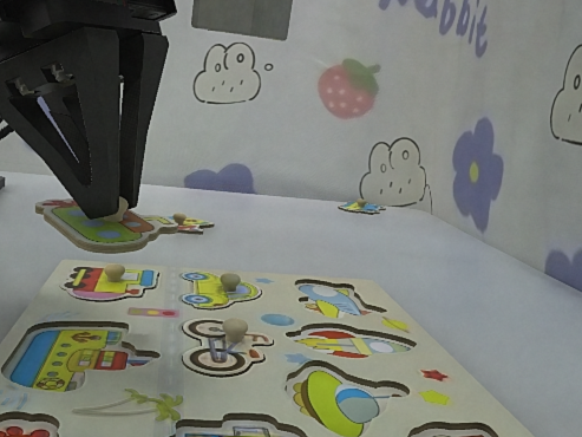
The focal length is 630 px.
How far away does pixel (x=570, y=372) sit from the point where this was shot, in millimeters? Leave out the unit.
347
How far away does pixel (x=497, y=352) sit from the point where this was shot, in millimeters? Leave out the unit.
364
How far away does pixel (x=257, y=343) sit from the point where this was shot, in millimeters? Leave out the unit.
314
How far away does pixel (x=494, y=421) sit from the point where this was shot, in millimeters? Leave out the unit.
264
How far away does pixel (x=244, y=250) sit from the point where this was shot, in millimeters? Leave out the unit.
536
How far away does pixel (x=440, y=222) sit from the point where this was shot, in millimeters? Leave out the unit.
812
How far back from the lens is pixel (x=105, y=151), in millimeters? Leave out the unit.
263
Let me check the distance from pixel (x=497, y=352) to pixel (x=494, y=421). In millimeters, please. Leave out the unit.
105
